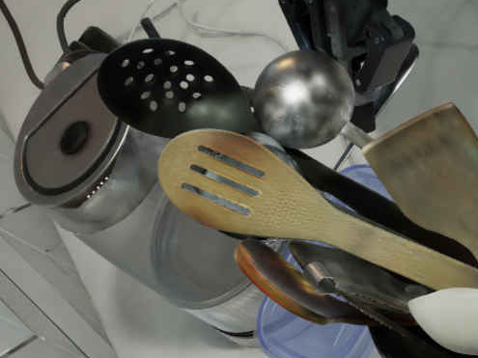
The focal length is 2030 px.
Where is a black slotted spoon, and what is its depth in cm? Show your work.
Position in the image: (227, 108)
Edges: (98, 90), (239, 85)
Span in the image = √((239 − 98)² + (90 − 85)²) = 141 px
Real span ≈ 9.1 cm
Distance from the camera = focal length × real span / span in the image = 2030 × 9.1 / 141 = 131.0 cm
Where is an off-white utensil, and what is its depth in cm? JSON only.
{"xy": [467, 329], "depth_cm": 121.4}
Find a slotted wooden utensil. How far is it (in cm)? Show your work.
Position in the image: (288, 212)
Edges: (159, 159), (438, 252)
Span in the image = √((438 − 159)² + (252 − 159)²) = 294 px
Real span ≈ 18.8 cm
Distance from the camera = focal length × real span / span in the image = 2030 × 18.8 / 294 = 129.8 cm
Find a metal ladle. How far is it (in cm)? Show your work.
Position in the image: (299, 86)
Edges: (253, 99), (355, 99)
Span in the image = 355 − 253 = 102 px
Real span ≈ 6.6 cm
Distance from the camera = focal length × real span / span in the image = 2030 × 6.6 / 102 = 131.4 cm
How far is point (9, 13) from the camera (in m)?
1.992
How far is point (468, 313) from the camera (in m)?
1.210
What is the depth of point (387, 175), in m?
1.152
